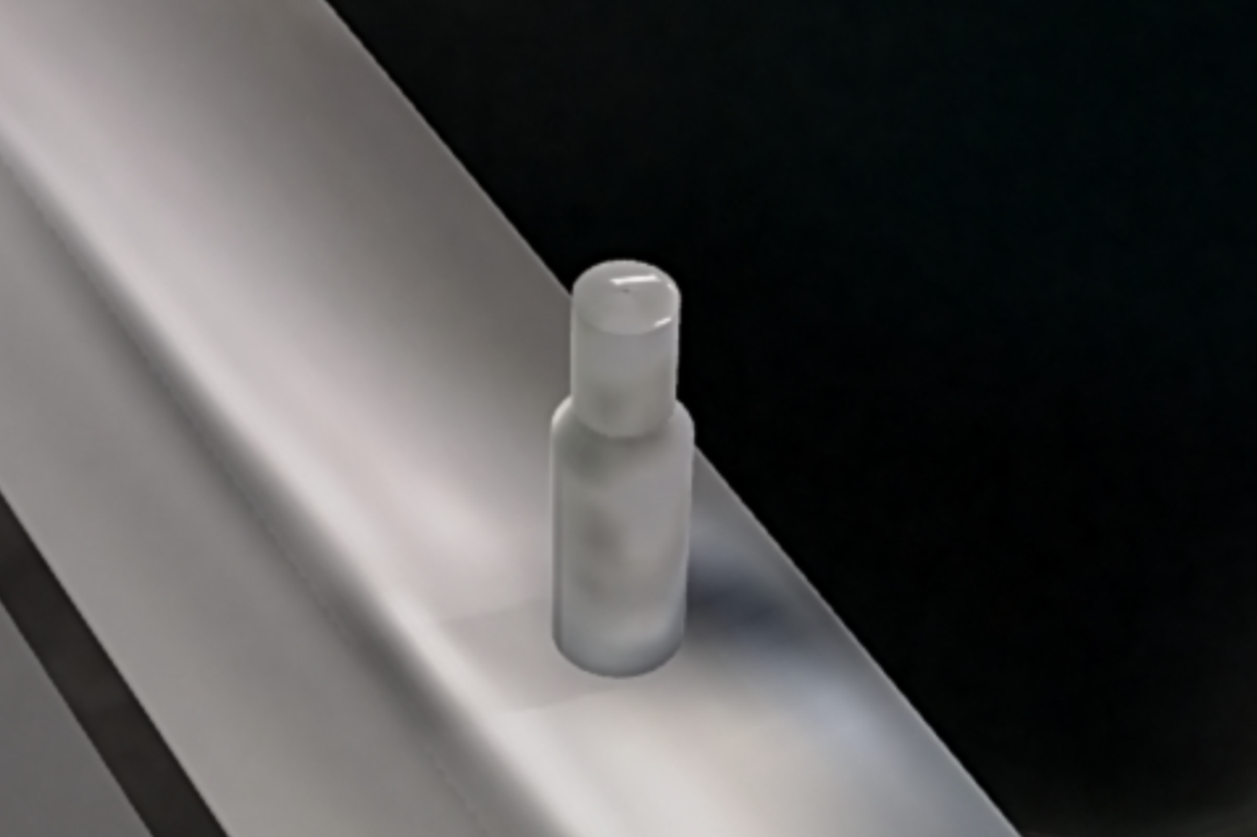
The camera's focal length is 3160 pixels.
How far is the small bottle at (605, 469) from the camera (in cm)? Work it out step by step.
True size ≈ 3.7 cm
Edge pixels: (549, 469), (690, 469)
Size in the image = 690 - 549 = 141 px
Distance = focal length × true size / size in the image = 3160 × 3.7 / 141 = 82.9 cm
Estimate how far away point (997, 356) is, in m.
1.05
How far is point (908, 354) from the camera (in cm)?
106.9
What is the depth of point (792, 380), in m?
1.12
